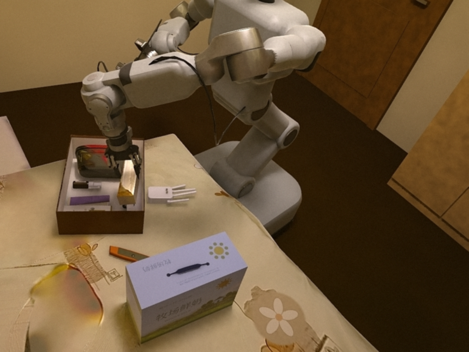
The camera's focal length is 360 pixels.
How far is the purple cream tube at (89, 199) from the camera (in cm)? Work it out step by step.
Physical size: about 12.2 cm
Endpoints: (70, 201), (109, 199)
Size in pixels = sqrt((109 - 70)^2 + (201 - 199)^2) = 39 px
Depth = focal length * physical size / size in pixels = 360 * 12.2 / 39 = 112.6 cm
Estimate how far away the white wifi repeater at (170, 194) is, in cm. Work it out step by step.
Physical size: about 17.4 cm
Endpoints: (147, 196), (196, 192)
Size in pixels = sqrt((196 - 147)^2 + (196 - 192)^2) = 49 px
Depth = focal length * physical size / size in pixels = 360 * 17.4 / 49 = 127.8 cm
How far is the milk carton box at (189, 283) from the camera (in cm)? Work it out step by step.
Physical size: about 31.9 cm
Endpoints: (127, 306), (246, 264)
Size in pixels = sqrt((246 - 127)^2 + (306 - 264)^2) = 126 px
Depth = focal length * physical size / size in pixels = 360 * 31.9 / 126 = 91.1 cm
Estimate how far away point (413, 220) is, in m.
2.34
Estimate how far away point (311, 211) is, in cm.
219.1
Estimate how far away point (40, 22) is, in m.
2.22
